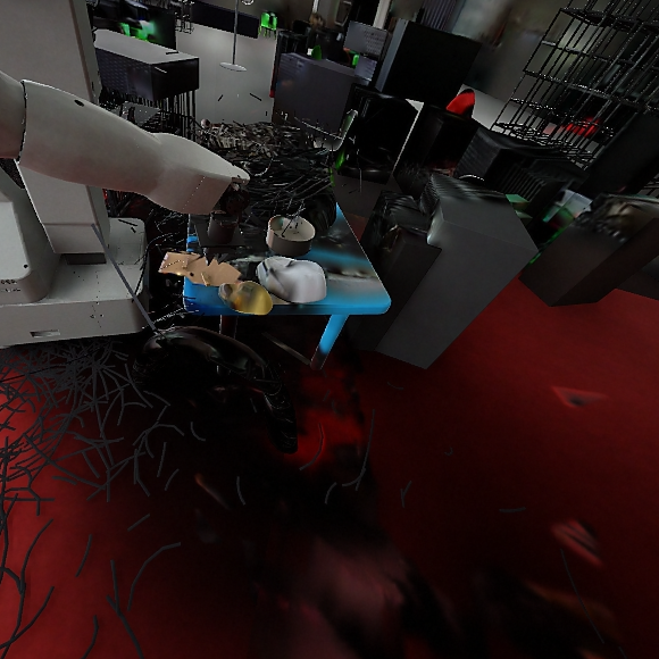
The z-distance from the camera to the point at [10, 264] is 73.2 cm.
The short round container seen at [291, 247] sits 90.7 cm from the camera.
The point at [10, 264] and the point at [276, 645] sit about 120.5 cm from each other.
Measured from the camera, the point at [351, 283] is 94.4 cm away.
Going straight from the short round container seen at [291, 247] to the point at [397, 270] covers 40.2 cm.
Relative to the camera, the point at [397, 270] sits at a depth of 110.1 cm.
